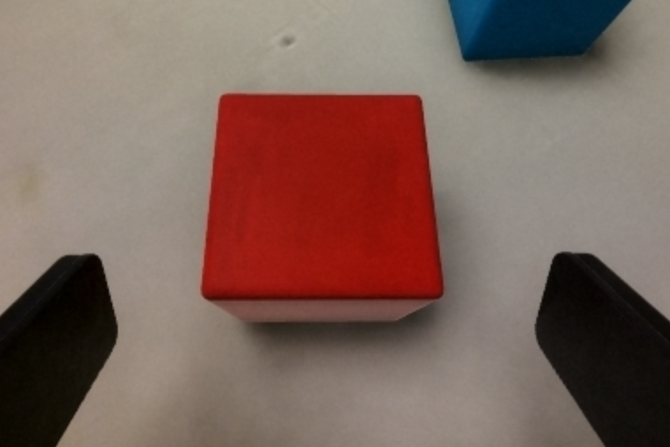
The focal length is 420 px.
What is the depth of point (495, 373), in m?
0.125
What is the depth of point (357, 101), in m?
0.101
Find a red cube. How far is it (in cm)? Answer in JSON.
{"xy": [317, 189], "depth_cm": 9.2}
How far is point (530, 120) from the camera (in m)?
0.158
